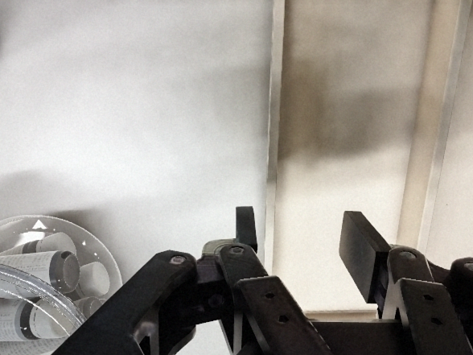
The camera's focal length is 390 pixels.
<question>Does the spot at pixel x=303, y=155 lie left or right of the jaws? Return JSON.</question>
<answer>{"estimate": "right"}</answer>
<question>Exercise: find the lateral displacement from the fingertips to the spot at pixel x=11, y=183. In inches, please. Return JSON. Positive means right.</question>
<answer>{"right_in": -6.4}</answer>
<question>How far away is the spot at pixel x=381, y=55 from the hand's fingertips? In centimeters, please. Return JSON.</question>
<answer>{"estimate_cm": 11.6}</answer>
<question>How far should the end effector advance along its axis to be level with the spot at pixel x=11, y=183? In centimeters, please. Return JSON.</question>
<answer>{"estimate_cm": 7.3}</answer>
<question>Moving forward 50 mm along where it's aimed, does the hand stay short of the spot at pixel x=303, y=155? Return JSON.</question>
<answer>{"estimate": true}</answer>
